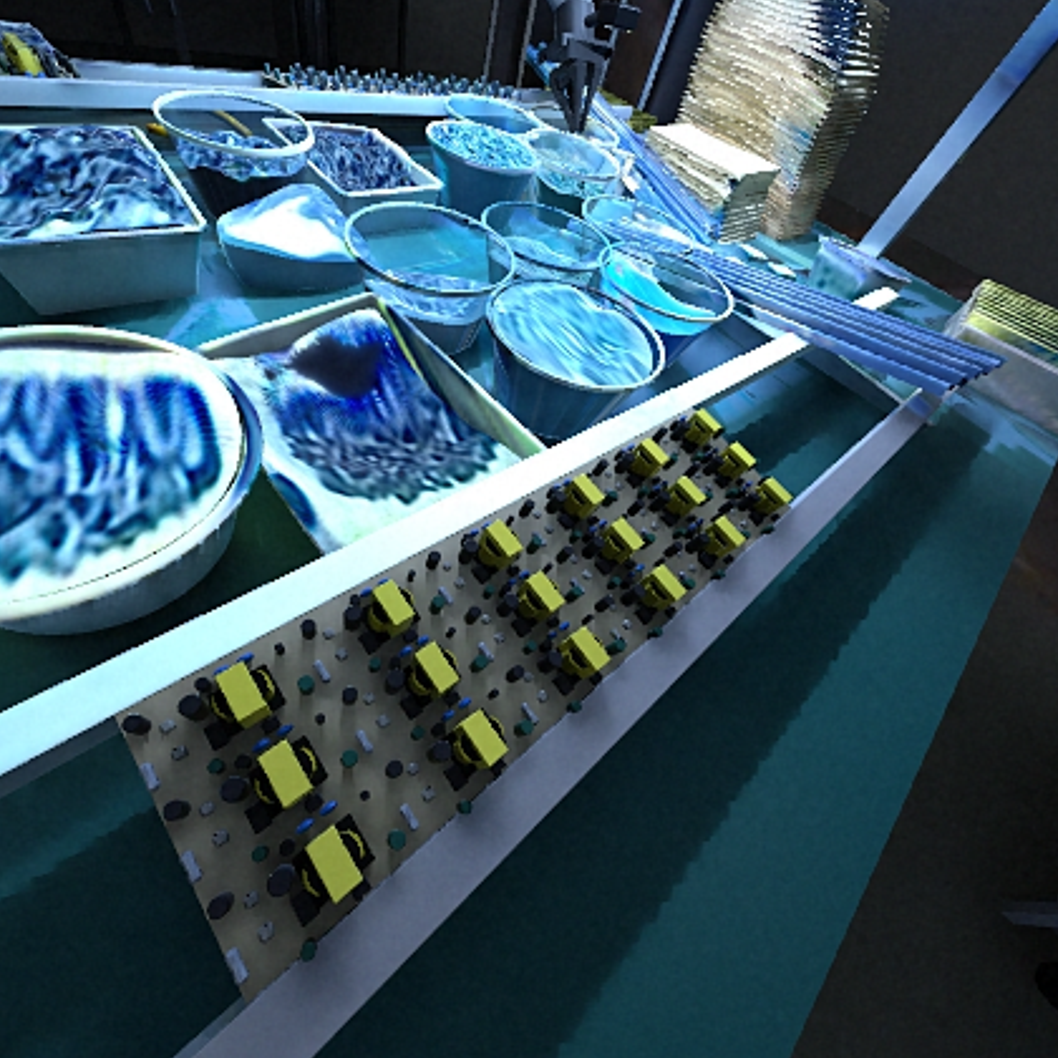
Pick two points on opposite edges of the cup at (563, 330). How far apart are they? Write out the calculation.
Physical span ≈ 14.4 cm
Opposite edges: (498, 297), (649, 373)
Apparent span = √((649 − 498)² + (373 − 297)²) = 169 px
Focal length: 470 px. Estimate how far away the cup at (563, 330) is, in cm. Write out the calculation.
Distance = focal length × physical span / apparent span = 470 × 14.4 / 169 = 40.0 cm
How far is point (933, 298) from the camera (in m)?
0.89
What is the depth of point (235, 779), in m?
0.17
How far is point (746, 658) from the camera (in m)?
0.34
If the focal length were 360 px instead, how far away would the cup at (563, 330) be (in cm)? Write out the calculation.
Distance = focal length × physical span / apparent span = 360 × 14.4 / 169 = 30.7 cm
